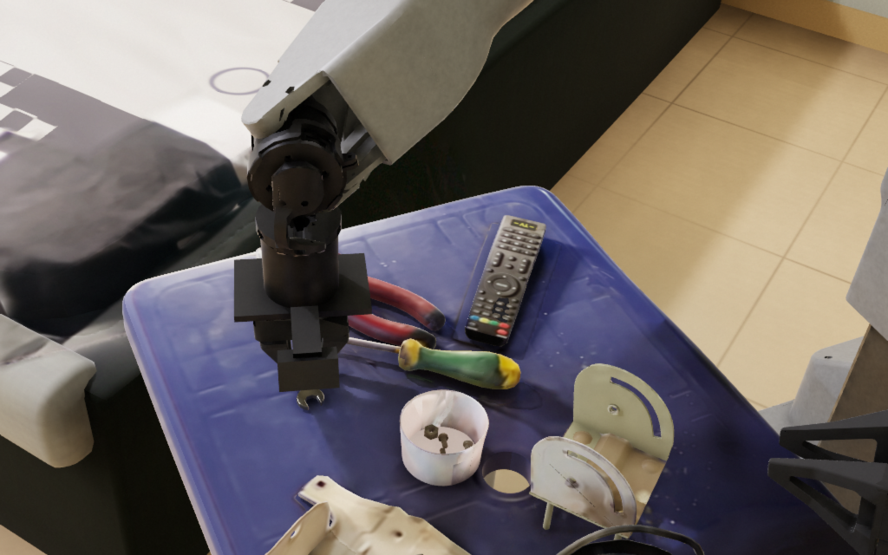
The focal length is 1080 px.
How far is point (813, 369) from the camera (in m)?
1.374
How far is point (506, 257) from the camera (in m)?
1.001
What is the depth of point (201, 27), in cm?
161.7
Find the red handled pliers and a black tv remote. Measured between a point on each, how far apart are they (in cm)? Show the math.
Red handled pliers: at (430, 311), depth ≈ 93.9 cm
Black tv remote: at (519, 243), depth ≈ 101.7 cm
Offset across the image ≈ 10.4 cm
Depth offset = 101.7 − 93.9 = 7.8 cm
Distance = √(offset across the image² + depth offset²) = √(10.4² + 7.8²) = 13.0 cm
